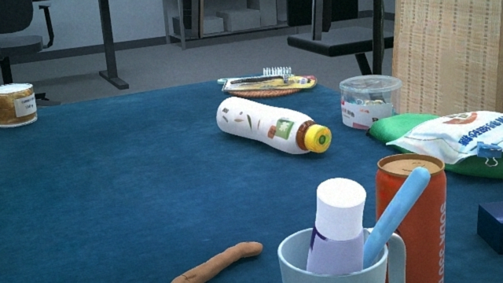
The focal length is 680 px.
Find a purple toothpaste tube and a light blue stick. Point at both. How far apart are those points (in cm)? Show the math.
Purple toothpaste tube: at (322, 258), depth ≈ 46.3 cm
Light blue stick: at (375, 241), depth ≈ 50.0 cm
Gap across the image ≈ 4.3 cm
Depth gap = 50.0 - 46.3 = 3.7 cm
Total distance = √(gap across the image² + depth gap²) = √(4.3² + 3.7²) = 5.7 cm
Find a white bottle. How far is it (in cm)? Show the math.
Location: (260, 126)
Edge pixels: (260, 141), (271, 106)
Size in pixels = √((271 - 260)² + (141 - 106)²) = 37 px
Real size ≈ 5.8 cm
Distance from the camera = focal length × real size / size in pixels = 680 × 5.8 / 37 = 106.6 cm
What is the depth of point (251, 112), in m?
1.081
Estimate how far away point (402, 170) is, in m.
0.571
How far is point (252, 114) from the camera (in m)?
1.077
